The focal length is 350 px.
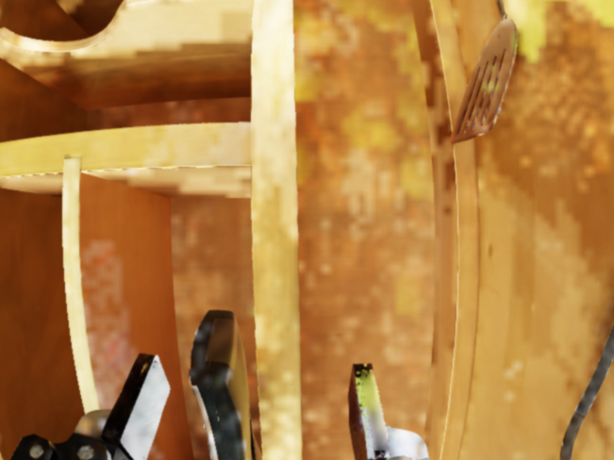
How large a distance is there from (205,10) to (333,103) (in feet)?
0.496

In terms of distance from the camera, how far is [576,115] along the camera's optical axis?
5.38 inches

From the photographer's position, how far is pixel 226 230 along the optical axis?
267 millimetres

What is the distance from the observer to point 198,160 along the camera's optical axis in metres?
0.129

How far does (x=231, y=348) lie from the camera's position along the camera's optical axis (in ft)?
0.387

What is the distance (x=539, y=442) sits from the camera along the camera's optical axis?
0.503 ft

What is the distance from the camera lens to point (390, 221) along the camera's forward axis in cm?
27.8

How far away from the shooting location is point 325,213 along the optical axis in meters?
0.274

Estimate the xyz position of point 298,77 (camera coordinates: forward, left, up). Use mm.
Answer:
(271, 7, 126)

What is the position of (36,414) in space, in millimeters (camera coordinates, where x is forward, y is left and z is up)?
(163, 180, -125)

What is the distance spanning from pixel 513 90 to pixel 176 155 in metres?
0.203

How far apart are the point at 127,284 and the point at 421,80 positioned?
27.8 centimetres

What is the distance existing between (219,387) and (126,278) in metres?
0.105

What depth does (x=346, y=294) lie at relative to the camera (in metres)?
0.275

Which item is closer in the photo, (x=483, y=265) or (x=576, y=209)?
(x=576, y=209)

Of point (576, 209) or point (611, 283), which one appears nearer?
point (611, 283)

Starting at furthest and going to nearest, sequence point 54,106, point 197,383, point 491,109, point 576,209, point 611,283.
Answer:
point 54,106, point 491,109, point 576,209, point 611,283, point 197,383
